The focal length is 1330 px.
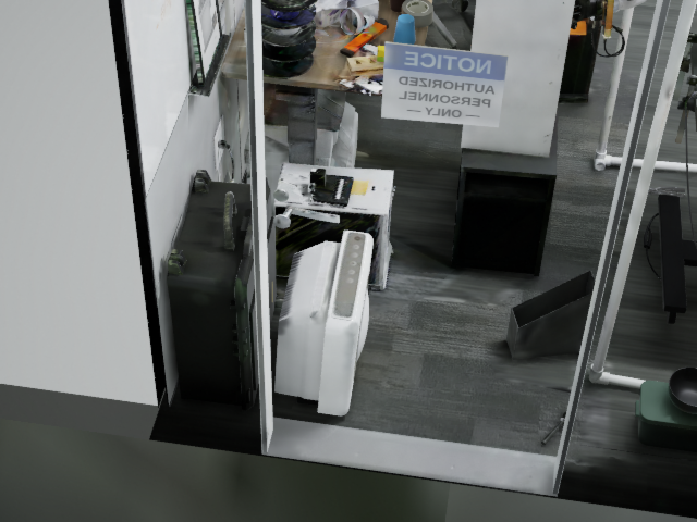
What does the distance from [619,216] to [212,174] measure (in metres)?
1.674

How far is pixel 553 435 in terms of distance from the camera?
4.196 meters

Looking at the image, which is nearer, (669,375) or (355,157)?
(669,375)

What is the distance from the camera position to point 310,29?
4.258 m

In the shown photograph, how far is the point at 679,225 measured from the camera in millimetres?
4723

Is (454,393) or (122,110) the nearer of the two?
(122,110)

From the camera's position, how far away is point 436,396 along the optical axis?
169.17 inches

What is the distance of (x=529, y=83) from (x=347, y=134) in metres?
0.921

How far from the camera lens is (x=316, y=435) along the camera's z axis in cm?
416.9

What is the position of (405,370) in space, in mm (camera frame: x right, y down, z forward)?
(188, 361, 4372)

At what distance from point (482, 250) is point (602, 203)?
607 millimetres

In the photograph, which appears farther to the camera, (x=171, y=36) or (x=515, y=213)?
(x=515, y=213)

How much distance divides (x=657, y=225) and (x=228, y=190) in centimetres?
169.7

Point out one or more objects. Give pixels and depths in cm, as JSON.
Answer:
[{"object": "night stand", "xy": [482, 231], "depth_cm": 457.9}, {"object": "white air purifier", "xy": [332, 271], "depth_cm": 406.6}, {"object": "black framed panel", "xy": [209, 17], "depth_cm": 396.8}]

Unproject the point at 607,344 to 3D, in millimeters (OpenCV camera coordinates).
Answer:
(818, 263, 4193)

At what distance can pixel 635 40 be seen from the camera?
571.4 cm

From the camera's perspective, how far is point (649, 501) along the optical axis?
402.7 cm

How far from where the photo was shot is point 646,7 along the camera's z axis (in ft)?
19.347
